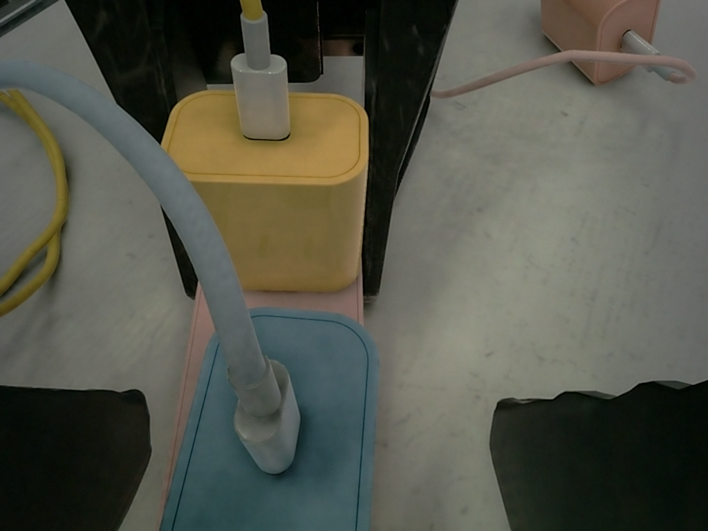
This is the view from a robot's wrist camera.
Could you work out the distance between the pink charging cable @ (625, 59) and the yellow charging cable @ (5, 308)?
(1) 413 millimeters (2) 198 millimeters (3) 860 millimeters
2

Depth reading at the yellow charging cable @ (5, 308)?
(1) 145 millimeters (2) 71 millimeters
1

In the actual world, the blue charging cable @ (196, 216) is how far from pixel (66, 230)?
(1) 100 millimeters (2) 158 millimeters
2

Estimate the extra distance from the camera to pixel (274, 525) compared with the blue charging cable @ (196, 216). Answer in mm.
21 millimeters

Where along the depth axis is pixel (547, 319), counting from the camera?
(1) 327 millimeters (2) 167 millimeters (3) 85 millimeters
2

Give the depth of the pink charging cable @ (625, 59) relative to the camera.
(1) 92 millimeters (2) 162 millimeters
2

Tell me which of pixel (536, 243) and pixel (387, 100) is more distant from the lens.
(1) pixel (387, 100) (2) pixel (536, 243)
2

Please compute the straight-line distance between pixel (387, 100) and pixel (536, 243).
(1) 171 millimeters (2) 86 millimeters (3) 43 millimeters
2

